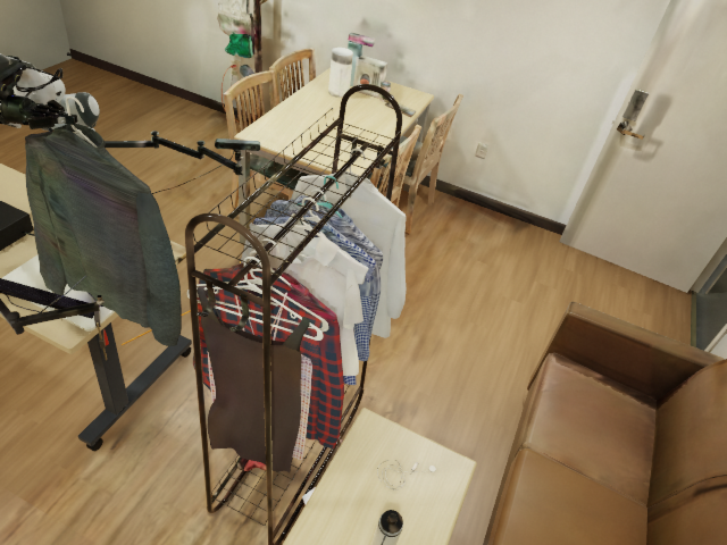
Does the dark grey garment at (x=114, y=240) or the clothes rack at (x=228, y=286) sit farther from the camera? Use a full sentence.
Of the dark grey garment at (x=114, y=240) and the clothes rack at (x=228, y=286), the camera is farther from the dark grey garment.
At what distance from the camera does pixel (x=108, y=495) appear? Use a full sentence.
The depth of pixel (x=108, y=495) is 2.40 m.
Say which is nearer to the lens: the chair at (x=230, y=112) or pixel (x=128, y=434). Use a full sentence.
Comparing how far the chair at (x=230, y=112) and pixel (x=128, y=434) are from the camera, the nearer is pixel (x=128, y=434).
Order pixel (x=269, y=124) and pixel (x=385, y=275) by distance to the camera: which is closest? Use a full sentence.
Looking at pixel (x=269, y=124) and pixel (x=385, y=275), the camera sits closer to pixel (x=385, y=275).
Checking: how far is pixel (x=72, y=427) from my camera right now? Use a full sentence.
From the viewpoint of this photo, pixel (x=72, y=427) is 2.61 m away.
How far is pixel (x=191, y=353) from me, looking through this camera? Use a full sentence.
Pixel (x=191, y=353) sits 3.00 m from the camera.
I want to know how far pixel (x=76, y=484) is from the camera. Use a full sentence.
Pixel (x=76, y=484) has a depth from the camera of 2.42 m.
